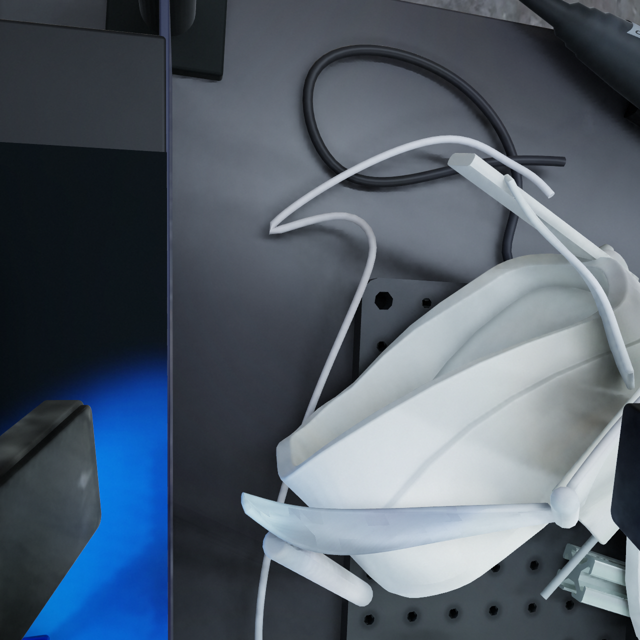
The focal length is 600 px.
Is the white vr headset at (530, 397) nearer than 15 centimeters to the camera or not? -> Nope.
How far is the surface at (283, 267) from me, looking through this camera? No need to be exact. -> 33 centimeters.
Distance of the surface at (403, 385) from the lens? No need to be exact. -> 32 centimeters.
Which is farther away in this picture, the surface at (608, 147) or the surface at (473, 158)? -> The surface at (608, 147).
